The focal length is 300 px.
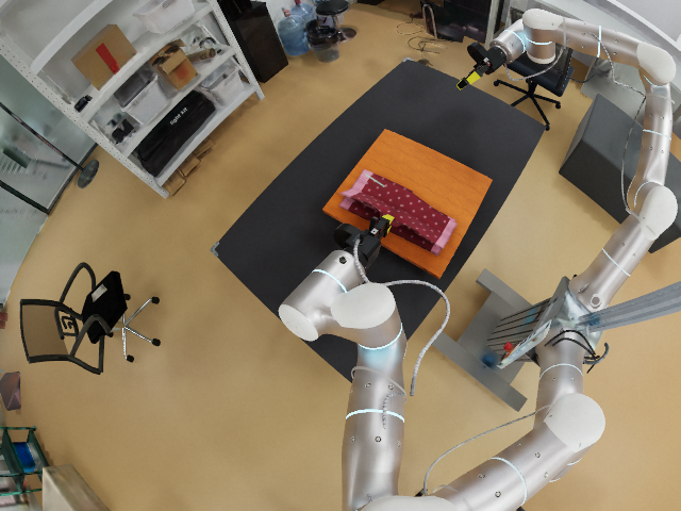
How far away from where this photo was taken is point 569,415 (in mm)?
369

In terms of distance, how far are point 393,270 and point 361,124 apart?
0.582 meters

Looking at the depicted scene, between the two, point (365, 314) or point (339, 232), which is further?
point (339, 232)

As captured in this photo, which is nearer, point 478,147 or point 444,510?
point 444,510

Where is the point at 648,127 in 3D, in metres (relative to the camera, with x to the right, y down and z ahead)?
(0.870, -0.362, 0.481)

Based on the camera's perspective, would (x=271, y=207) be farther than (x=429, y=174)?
Yes

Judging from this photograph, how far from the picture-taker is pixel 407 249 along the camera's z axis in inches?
31.78

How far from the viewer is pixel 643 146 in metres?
0.521

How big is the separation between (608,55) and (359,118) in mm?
899

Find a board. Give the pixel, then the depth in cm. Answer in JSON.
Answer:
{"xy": [412, 168], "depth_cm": 88.6}

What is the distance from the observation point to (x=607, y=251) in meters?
0.633

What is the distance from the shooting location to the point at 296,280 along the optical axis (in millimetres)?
914

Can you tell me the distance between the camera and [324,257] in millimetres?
924

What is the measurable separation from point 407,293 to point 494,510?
2.057 ft

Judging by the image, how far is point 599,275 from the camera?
0.645 metres

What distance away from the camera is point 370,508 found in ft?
0.879

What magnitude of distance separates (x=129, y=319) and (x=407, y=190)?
197.0 cm

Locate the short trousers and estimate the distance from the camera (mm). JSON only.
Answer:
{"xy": [425, 225], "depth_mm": 806}

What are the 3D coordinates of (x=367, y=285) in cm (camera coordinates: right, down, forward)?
(5.2, 5.8, 57.4)
